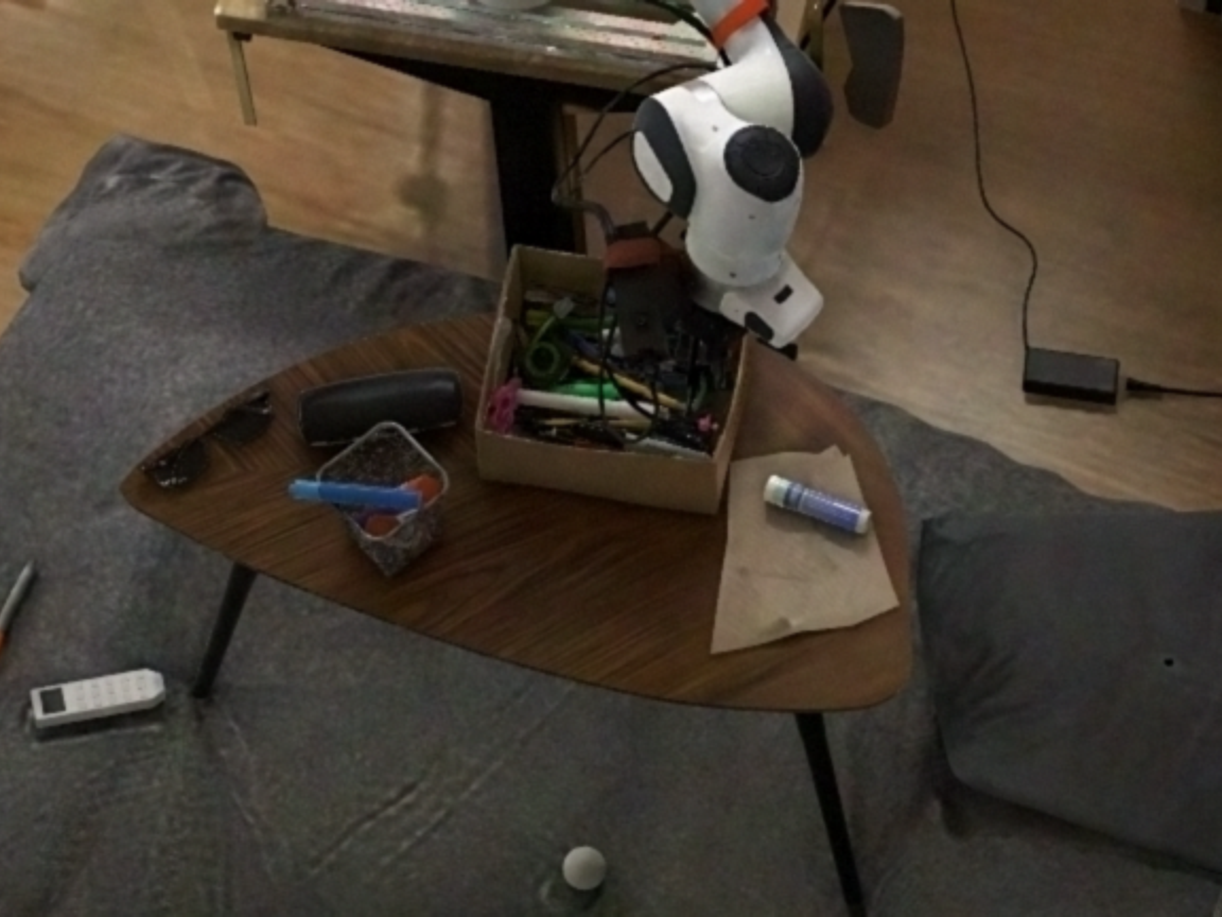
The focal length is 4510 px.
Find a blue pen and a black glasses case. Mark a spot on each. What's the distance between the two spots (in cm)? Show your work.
Blue pen: at (374, 495), depth ~ 413.8 cm
Black glasses case: at (372, 402), depth ~ 428.2 cm
Gap across the image ~ 8.8 cm
Depth gap = 428.2 - 413.8 = 14.4 cm
Straight-line distance = sqrt(gap across the image**2 + depth gap**2) = sqrt(8.8**2 + 14.4**2) = 16.9 cm
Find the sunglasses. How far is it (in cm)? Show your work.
Location: (187, 463)
Edges: (155, 480), (269, 405)
Size in the image = sqrt((269 - 155)**2 + (480 - 405)**2) = 136 px
Physical size ~ 13.0 cm
Distance from the camera = focal length * physical size / size in the image = 4510 * 13.0 / 136 = 431.1 cm
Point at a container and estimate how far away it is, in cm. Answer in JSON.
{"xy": [378, 552], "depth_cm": 417.7}
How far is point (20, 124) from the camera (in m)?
5.601
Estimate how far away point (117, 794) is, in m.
4.640
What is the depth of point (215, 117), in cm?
560.0
